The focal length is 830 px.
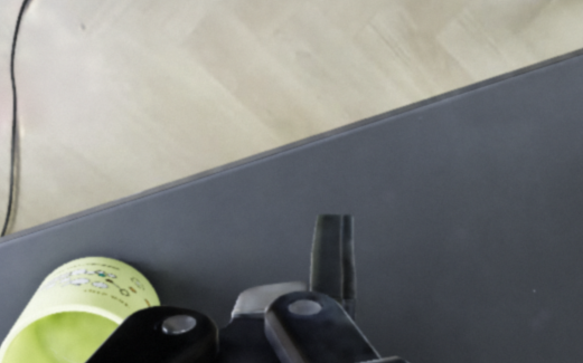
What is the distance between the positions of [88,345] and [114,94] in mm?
750

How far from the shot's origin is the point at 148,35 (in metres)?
1.232

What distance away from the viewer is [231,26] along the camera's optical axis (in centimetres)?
124.1

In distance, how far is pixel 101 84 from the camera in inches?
48.75

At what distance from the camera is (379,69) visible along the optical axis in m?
1.275

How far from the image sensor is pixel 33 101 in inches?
48.54

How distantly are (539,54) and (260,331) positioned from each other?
49.27 inches

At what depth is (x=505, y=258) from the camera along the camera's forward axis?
1.861ft

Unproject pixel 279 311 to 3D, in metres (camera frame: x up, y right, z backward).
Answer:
(-0.019, -0.002, -0.122)

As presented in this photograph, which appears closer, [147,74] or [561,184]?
[561,184]

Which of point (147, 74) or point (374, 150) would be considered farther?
point (147, 74)

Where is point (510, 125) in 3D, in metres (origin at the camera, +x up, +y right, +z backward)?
(0.037, 0.145, -0.550)

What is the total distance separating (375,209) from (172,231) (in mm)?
134

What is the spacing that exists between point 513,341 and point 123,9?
2.750ft

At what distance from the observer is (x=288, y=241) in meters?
0.550

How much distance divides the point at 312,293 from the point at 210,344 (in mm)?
19

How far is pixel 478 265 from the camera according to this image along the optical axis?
22.30 inches

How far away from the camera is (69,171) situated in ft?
4.126

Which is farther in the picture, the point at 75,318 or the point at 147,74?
the point at 147,74

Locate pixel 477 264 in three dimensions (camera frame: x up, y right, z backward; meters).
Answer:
(-0.056, 0.127, -0.566)

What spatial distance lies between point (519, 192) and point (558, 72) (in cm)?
8.3
